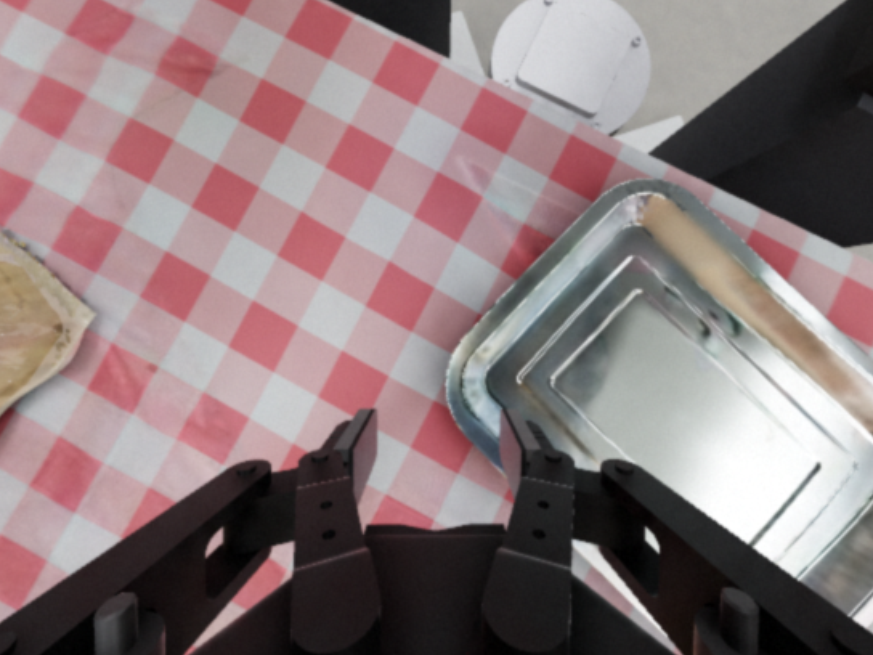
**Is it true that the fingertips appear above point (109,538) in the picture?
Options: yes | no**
yes

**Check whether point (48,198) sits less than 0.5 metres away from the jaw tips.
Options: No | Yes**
Yes

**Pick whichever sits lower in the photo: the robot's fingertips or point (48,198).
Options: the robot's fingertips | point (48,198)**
the robot's fingertips

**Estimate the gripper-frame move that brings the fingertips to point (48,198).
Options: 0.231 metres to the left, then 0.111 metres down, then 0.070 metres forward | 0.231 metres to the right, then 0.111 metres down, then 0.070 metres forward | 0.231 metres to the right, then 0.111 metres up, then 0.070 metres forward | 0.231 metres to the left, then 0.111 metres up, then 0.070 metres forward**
0.231 metres to the left, then 0.111 metres up, then 0.070 metres forward

